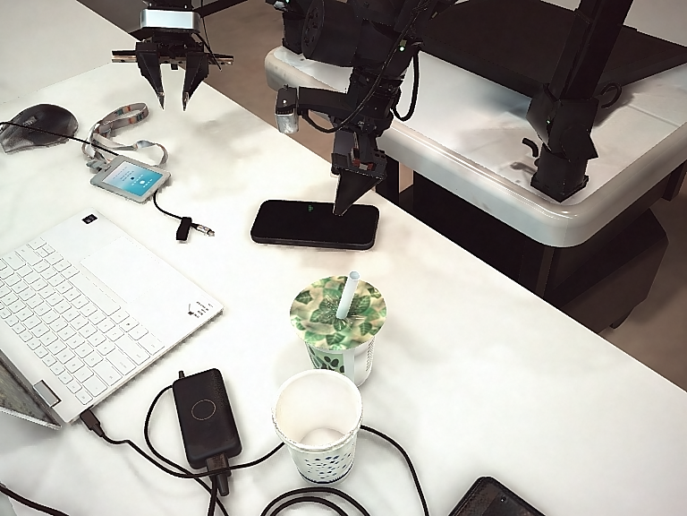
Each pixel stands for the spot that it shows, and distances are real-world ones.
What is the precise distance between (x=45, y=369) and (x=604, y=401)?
0.589 metres

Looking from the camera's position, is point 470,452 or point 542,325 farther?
point 542,325

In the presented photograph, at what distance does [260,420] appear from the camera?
0.642 meters

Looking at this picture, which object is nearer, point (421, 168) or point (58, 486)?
point (58, 486)

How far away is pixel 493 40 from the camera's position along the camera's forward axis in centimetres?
115.1

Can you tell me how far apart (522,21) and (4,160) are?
945 mm

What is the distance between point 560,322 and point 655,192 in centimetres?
94.1

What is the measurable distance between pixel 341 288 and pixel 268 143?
440 millimetres

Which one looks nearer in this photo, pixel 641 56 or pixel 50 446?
pixel 50 446

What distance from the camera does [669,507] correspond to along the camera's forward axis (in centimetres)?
55.6

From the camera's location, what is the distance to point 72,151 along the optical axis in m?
1.021

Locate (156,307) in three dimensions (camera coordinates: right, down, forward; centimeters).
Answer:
(-22.1, 5.9, 75.0)

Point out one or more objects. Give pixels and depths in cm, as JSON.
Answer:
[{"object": "black power adapter", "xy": [213, 432], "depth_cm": 61.1}, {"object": "white cup", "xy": [328, 407], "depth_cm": 59.3}, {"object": "grey lanyard", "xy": [98, 135], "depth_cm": 102.0}, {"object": "black phone", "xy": [288, 218], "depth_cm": 85.4}, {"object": "white laptop", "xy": [103, 334], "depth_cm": 72.4}]

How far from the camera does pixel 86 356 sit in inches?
27.60

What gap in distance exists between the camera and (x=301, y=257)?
31.99 inches

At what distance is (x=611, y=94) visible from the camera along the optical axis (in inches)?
40.98

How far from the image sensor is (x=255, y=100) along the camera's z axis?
2580mm

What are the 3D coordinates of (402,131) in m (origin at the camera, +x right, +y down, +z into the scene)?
(0.093, -0.201, 1.007)
